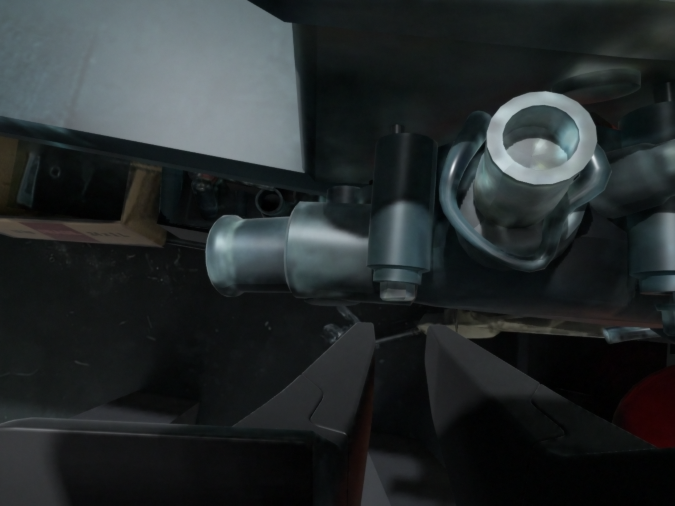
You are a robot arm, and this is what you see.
What depth does the camera see the grey engine component located at (489,224) at? Give it in inches. A rough figure will do. Answer in a sentence. Answer: The grey engine component located at (489,224) is at a depth of 3 inches.
Of the spot at (416,40) and the spot at (230,198), which has the smaller depth? Answer in a sentence. Answer: Checking the spot at (416,40) against the spot at (230,198), the one with less depth is the spot at (416,40).
33 inches: is the spot at (131,225) farther than that from the camera? Answer: No.
Has the spot at (344,224) got more than 3 inches of space between it and the camera? Answer: Yes.
Report the point-to-point distance between the grey engine component located at (489,224) and the spot at (131,225). Give it in inches. A rough figure will do. Answer in a sentence. Answer: In the real scene, the grey engine component located at (489,224) and the spot at (131,225) are separated by 26 inches, point to point.
Pick the farther one: the spot at (607,156) or the spot at (355,302). Answer in a sentence. Answer: From the camera's viewpoint, the farther of the spot at (607,156) and the spot at (355,302) is the spot at (355,302).
What's the 3D distance the spot at (355,302) to the spot at (607,156)? Give it in inches. A rough figure will do. Answer in a sentence. Answer: Measured point to point, the spot at (355,302) and the spot at (607,156) are 3 inches apart.
